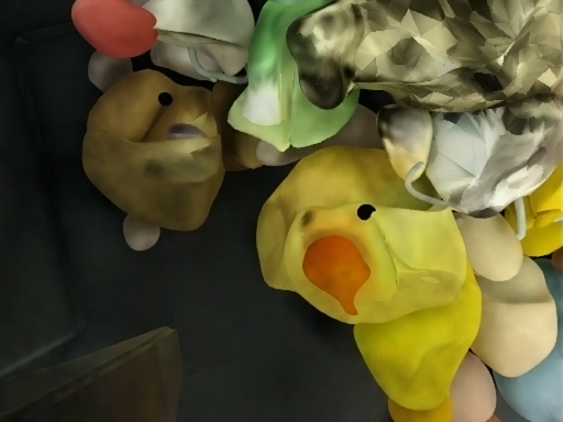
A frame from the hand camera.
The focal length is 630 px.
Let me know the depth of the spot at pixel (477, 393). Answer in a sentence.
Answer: From the look of it, the spot at pixel (477, 393) is 175 millimeters from the camera.
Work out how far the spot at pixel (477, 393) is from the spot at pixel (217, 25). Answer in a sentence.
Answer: The spot at pixel (217, 25) lies at a distance from the spot at pixel (477, 393) of about 122 millimeters.
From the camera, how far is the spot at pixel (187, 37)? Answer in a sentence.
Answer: The scene depth at the spot at pixel (187, 37) is 154 millimeters.
